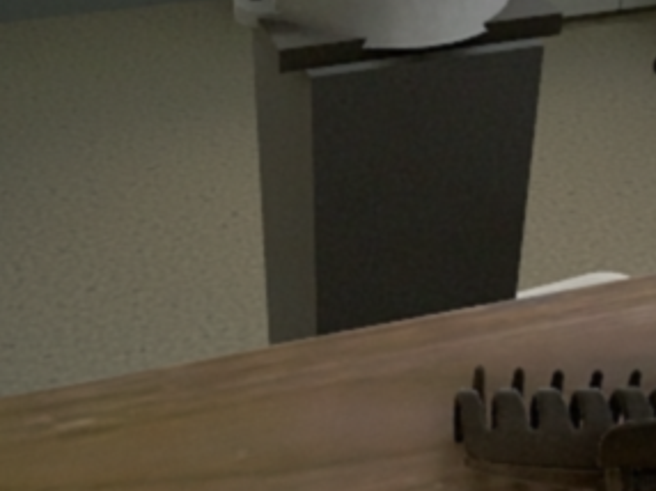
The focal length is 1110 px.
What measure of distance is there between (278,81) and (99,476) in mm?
377

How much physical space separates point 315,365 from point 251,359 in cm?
2.4

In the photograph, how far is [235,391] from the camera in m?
0.39

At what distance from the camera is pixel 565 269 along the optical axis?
195.0 centimetres

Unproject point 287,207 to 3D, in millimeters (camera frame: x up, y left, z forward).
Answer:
(24, 26, 725)

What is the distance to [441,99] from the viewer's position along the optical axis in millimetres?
642

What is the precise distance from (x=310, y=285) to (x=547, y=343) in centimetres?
30.4

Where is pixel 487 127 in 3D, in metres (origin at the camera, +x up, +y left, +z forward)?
(0.070, -0.095, 0.662)

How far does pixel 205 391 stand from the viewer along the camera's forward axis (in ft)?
1.28

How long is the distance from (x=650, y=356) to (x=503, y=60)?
0.28m

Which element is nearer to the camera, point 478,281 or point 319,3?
point 319,3

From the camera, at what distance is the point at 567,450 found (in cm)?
32.5

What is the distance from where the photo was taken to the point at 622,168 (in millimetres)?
2247

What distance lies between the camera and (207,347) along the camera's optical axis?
177.8 cm

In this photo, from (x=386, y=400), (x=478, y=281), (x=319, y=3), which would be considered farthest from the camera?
(x=478, y=281)

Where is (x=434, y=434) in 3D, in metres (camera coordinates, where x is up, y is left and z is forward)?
(-0.064, -0.036, 0.369)

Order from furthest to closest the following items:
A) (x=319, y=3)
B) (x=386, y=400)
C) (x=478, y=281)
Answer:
(x=478, y=281) → (x=319, y=3) → (x=386, y=400)

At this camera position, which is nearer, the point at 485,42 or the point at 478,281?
the point at 485,42

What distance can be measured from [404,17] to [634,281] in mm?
235

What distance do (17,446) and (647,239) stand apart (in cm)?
179.9

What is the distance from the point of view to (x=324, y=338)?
1.358ft

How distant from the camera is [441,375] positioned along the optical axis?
1.297 ft
